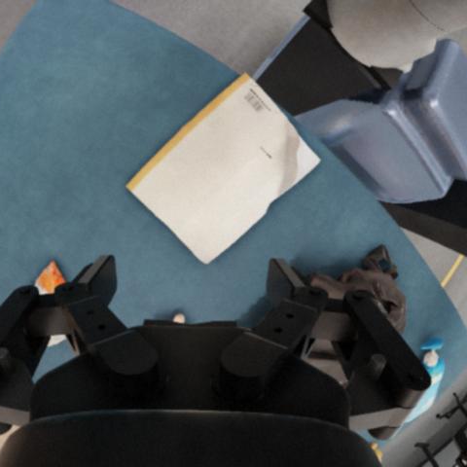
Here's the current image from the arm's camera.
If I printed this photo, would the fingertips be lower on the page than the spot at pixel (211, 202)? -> Yes.
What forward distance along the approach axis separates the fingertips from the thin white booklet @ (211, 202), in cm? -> That'd be 19.3 cm.
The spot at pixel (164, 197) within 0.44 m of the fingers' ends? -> Yes
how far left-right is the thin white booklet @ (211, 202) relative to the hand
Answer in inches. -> Around 0.9 in right.
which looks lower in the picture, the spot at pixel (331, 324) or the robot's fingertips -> In the picture, the spot at pixel (331, 324) appears lower than the robot's fingertips.
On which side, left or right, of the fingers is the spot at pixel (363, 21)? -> Looks like right.
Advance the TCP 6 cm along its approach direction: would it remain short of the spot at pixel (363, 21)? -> Yes
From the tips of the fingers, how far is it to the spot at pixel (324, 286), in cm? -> 22.8 cm in a straight line.
